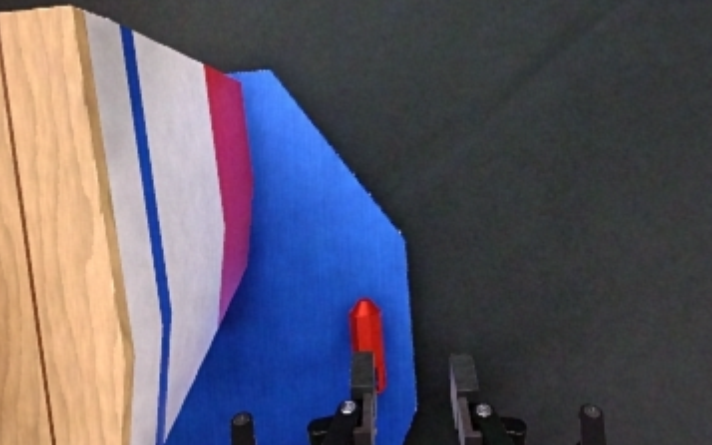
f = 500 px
| the point at [34, 288]-to-point at [593, 152] depth gap (mm) | 90 |
| the point at [573, 192] depth (mm) | 204 |
| the point at [72, 34] depth value (mm) | 99 |
| est. distance the point at [573, 192] to the point at [567, 274] (mm) | 35 |
| the point at [242, 212] depth estimate (mm) | 203 |
| range to the point at [493, 356] (mm) | 221 |
| the point at [567, 274] depth estimate (mm) | 210 |
| the point at [493, 356] / the point at [242, 212] distance (mm) | 125 |
